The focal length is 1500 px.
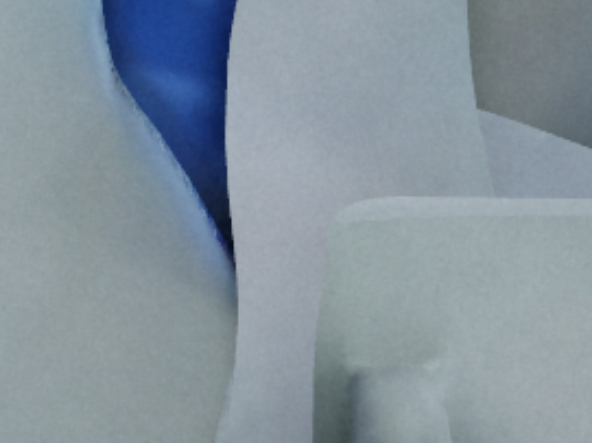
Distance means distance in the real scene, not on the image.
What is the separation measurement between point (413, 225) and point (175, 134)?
0.22m

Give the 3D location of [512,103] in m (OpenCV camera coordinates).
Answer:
(0.053, -0.029, 0.363)

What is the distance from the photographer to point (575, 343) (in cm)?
14.7

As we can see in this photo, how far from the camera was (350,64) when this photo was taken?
14.26 inches

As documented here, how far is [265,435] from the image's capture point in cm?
34.3

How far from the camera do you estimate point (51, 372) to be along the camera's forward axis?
1.144ft

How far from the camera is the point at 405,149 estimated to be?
1.169 ft

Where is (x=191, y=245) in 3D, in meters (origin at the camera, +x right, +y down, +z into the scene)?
(-0.025, 0.006, 0.357)

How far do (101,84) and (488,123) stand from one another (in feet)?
0.31

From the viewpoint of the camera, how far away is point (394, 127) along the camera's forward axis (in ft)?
1.17

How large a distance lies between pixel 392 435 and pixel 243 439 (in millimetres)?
215

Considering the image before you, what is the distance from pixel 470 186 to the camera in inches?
13.92

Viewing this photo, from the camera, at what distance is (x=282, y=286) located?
0.35 metres

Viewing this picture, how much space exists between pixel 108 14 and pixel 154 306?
0.255 feet

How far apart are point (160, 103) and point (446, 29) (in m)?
0.07

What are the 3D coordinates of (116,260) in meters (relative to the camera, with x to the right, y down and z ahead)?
(-0.042, 0.009, 0.355)

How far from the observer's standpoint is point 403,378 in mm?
138
